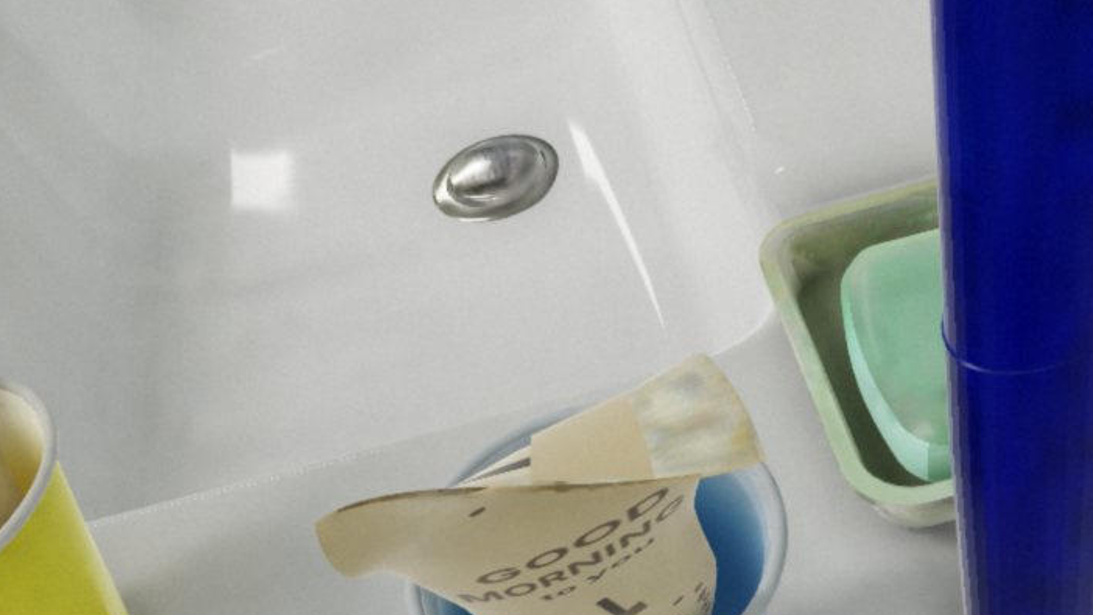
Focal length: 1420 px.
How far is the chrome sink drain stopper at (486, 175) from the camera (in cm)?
71.0
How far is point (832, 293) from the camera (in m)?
0.42
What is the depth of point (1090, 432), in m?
0.26
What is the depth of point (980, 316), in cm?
24.3
